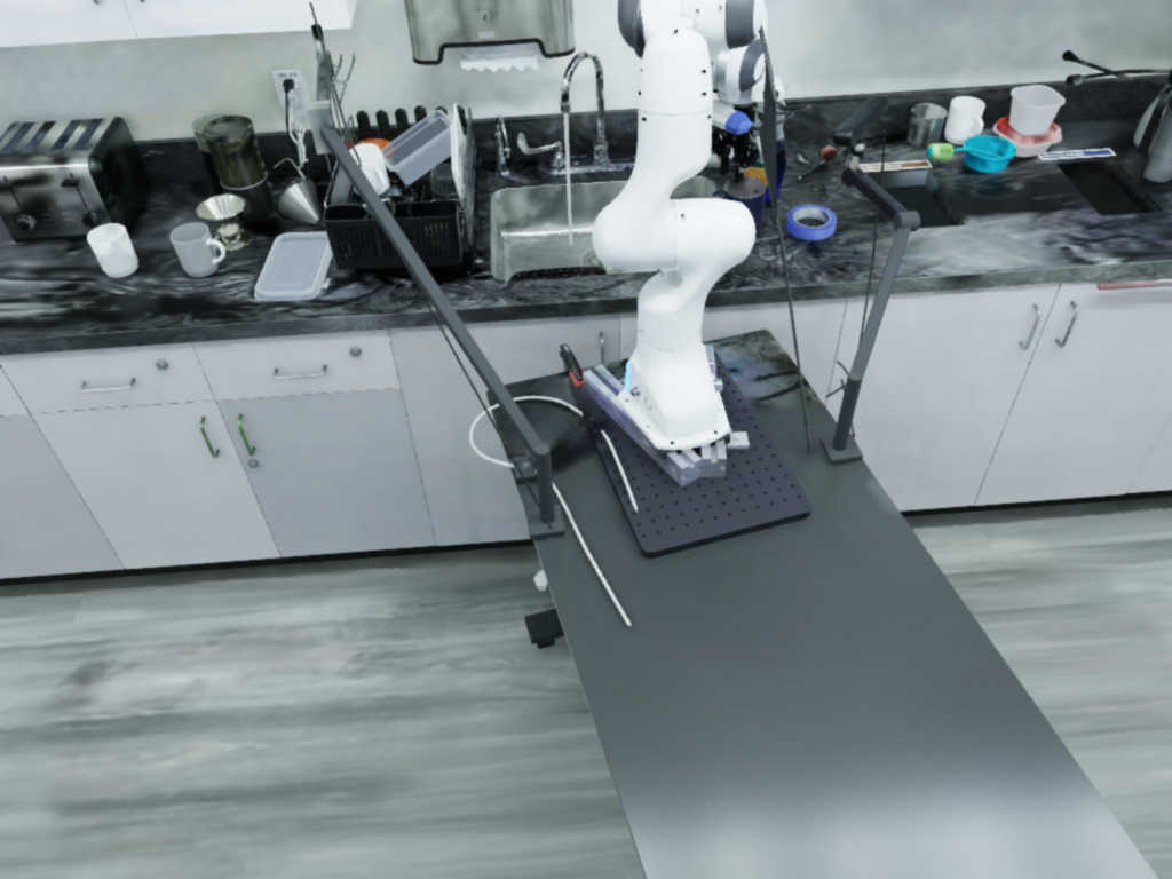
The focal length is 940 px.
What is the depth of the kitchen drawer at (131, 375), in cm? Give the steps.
Real size ≈ 39.6 cm
Endpoints: (12, 384), (203, 371)
Size in pixels = √((203 - 12)² + (384 - 371)²) = 191 px
Depth = focal length × real size / size in pixels = 940 × 39.6 / 191 = 194.9 cm
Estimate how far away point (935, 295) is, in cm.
197.4
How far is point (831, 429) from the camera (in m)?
1.737
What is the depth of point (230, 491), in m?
2.238
